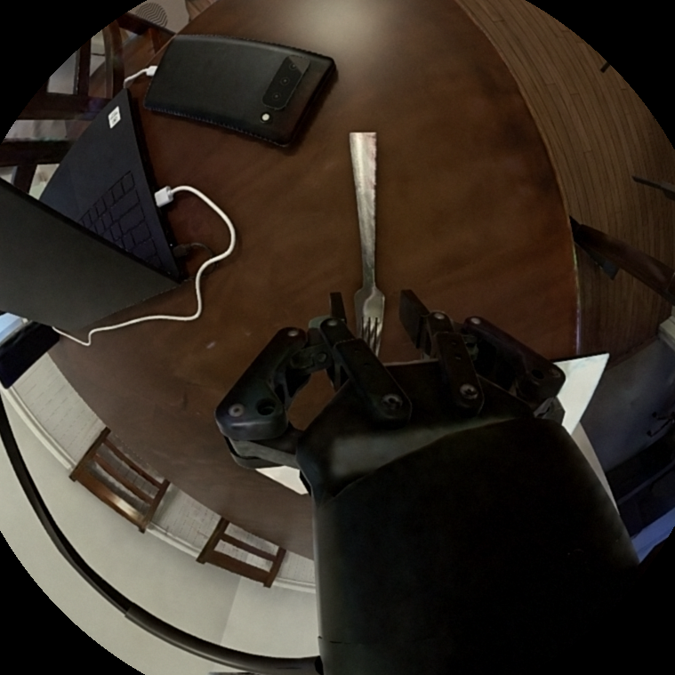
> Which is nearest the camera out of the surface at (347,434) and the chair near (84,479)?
The surface at (347,434) is nearer the lens.
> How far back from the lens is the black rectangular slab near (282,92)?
Its depth is about 12.9 cm.
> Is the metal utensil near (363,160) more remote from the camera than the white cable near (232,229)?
No
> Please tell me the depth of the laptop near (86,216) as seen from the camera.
Depth: 19.1 cm.
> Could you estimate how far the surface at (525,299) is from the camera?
Estimated at 20.1 cm.
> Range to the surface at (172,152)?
About 16.9 cm from the camera.
